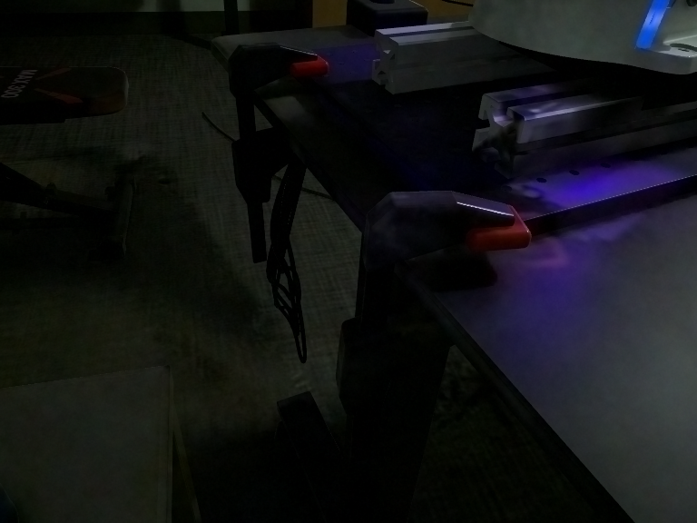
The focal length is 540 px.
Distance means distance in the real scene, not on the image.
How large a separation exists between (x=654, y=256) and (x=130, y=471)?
0.465 metres

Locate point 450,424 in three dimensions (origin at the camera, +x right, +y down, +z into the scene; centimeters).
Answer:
(20.5, 32.7, 108.0)

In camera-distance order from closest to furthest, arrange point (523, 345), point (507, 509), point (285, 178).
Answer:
point (523, 345) → point (285, 178) → point (507, 509)

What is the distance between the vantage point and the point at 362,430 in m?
0.344

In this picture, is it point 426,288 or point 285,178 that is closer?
point 426,288

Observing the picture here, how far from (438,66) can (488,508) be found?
807mm

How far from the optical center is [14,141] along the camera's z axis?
1.931 meters

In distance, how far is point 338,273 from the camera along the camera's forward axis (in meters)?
1.437

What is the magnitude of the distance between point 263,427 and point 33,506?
60.6 centimetres

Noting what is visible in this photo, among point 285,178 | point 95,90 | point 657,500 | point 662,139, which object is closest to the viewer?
point 657,500

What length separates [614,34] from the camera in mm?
308

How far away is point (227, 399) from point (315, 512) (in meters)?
0.298

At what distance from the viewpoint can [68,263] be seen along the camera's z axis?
4.629 ft

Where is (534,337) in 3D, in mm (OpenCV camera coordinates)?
(79, 32, 230)

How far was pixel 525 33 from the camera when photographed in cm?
32.5

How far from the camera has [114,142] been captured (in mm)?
1967

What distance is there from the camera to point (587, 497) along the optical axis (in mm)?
183

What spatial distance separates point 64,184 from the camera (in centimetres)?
171.7

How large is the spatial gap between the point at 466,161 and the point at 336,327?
3.220 feet

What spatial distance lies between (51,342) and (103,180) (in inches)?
28.61

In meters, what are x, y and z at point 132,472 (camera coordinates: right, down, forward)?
(-0.200, 0.195, 0.496)

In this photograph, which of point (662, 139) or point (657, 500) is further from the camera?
point (662, 139)

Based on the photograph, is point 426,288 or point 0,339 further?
point 0,339
